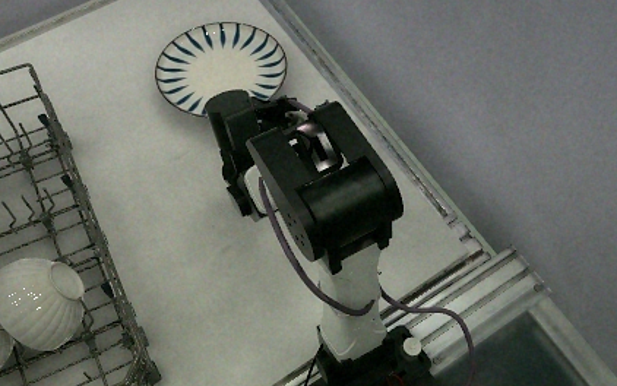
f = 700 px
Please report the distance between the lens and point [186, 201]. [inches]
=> 41.1
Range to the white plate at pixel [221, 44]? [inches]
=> 44.7
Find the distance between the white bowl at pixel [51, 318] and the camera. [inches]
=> 32.9
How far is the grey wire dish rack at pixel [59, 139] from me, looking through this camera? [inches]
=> 35.3
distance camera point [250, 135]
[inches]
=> 33.3
